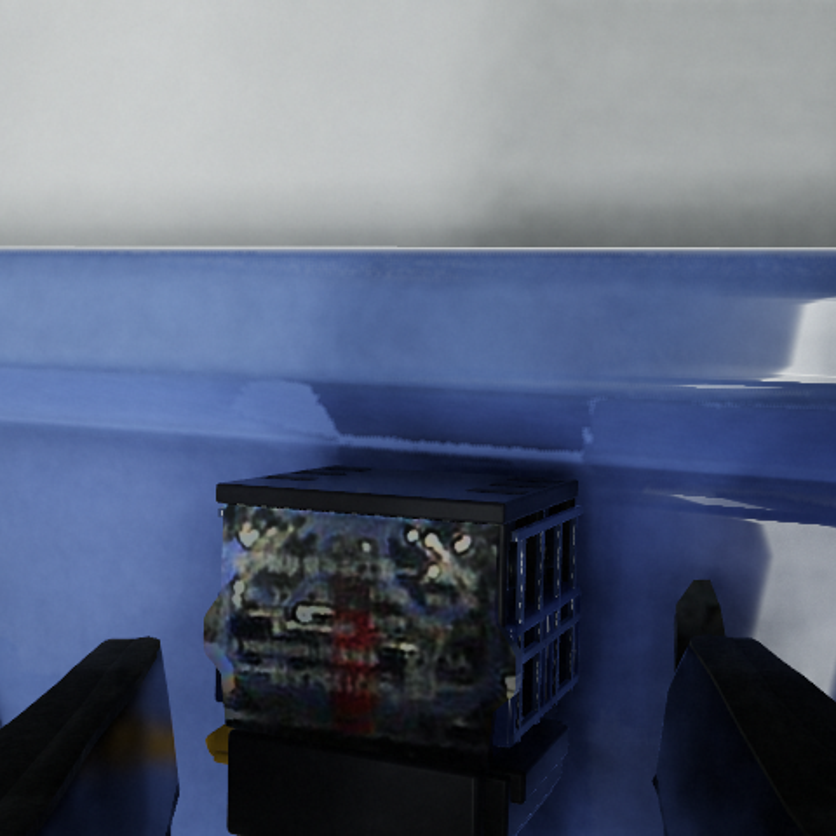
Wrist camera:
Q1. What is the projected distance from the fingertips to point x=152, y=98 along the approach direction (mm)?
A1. 63 millimetres

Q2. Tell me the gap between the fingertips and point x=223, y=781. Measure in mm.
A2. 54 millimetres

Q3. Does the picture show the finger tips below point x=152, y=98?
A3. yes

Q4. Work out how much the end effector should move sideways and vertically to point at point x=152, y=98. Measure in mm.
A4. 42 millimetres left / 58 millimetres up

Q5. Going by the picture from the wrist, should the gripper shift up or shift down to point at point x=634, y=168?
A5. up

